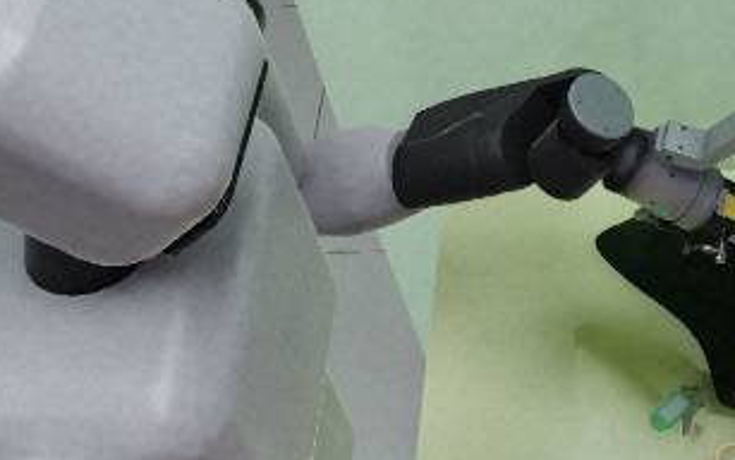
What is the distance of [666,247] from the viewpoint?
133.6cm

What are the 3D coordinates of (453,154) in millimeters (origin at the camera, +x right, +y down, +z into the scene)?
(70, -61, 1098)

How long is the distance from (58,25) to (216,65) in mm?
80

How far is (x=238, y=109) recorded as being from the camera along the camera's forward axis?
2.282 feet

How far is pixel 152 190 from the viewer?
659mm

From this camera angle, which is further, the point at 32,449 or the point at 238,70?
the point at 32,449

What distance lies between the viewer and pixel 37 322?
2.575ft

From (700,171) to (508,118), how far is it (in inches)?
6.31

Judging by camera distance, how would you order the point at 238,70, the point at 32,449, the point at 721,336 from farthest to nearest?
the point at 721,336 → the point at 32,449 → the point at 238,70

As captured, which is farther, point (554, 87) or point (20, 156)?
point (554, 87)

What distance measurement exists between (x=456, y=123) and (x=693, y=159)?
0.679 feet

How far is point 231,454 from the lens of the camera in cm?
77.7

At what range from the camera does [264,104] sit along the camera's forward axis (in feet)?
3.351

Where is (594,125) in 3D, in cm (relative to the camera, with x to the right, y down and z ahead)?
(17.3, -8.0, 102.2)

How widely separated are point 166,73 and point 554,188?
470 mm

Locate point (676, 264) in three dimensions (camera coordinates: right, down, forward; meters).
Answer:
(0.308, 0.035, 1.323)

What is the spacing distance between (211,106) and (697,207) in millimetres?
512

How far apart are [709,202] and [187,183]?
0.532 m

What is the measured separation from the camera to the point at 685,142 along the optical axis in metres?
1.032

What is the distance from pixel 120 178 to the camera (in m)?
0.653

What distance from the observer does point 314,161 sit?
46.90 inches

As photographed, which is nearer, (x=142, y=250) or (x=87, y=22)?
(x=87, y=22)

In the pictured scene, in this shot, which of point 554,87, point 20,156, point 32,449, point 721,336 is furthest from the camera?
point 721,336
